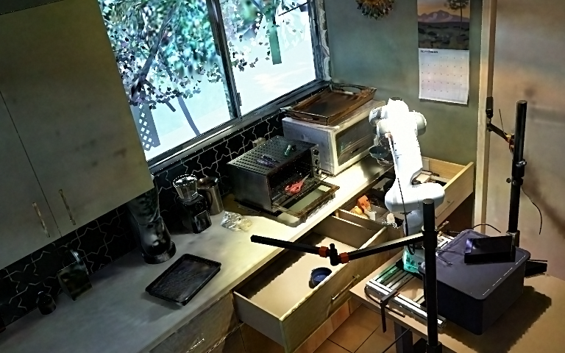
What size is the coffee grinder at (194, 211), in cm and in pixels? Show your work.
True size ≈ 31.3 cm
Endpoints: (184, 175), (200, 232)
Apparent size = sqrt((200 - 184)^2 + (232 - 175)^2) = 59 px
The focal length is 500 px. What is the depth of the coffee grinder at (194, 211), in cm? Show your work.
Depth = focal length * true size / apparent size = 500 * 31.3 / 59 = 265.3 cm
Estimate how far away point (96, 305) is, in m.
2.22
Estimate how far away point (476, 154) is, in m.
2.94
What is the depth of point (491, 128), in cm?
247.5
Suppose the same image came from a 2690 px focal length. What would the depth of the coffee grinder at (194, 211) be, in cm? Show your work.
Depth = focal length * true size / apparent size = 2690 * 31.3 / 59 = 1427.1 cm
